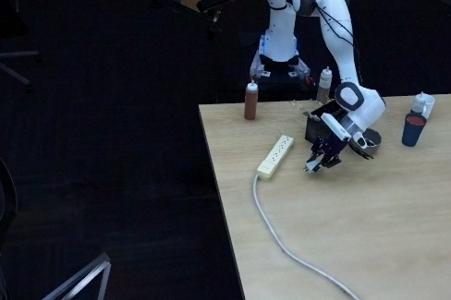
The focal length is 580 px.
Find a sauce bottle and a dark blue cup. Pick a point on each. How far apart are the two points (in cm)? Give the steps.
Sauce bottle: at (251, 106), depth ≈ 230.8 cm
Dark blue cup: at (409, 131), depth ≈ 230.3 cm
Offset in the image plane ≈ 63.8 cm
Depth offset = 230.8 − 230.3 = 0.5 cm
Distance = √(offset in the image plane² + depth offset²) = √(63.8² + 0.5²) = 63.8 cm
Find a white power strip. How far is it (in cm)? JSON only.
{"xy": [266, 165], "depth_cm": 210.1}
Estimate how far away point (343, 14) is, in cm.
204.2
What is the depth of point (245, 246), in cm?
184.1
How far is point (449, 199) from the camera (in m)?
2.14
